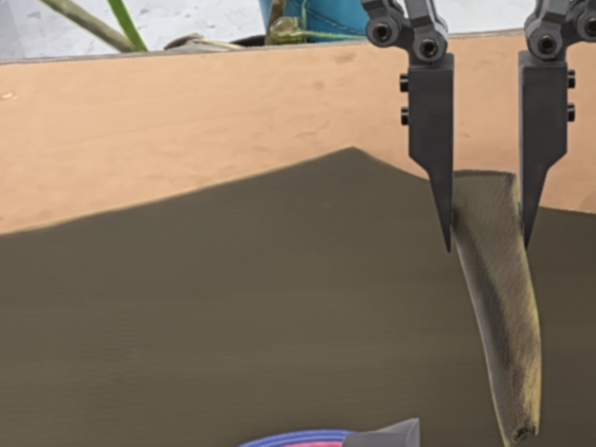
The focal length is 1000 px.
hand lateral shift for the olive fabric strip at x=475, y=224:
Left: 1.0 centimeters
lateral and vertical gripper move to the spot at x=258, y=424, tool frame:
Left: 8.7 centimeters; down: 4.0 centimeters
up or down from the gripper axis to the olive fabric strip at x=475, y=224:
Up
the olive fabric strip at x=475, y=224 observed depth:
29.6 centimeters
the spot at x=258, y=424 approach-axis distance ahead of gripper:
12.5 centimeters
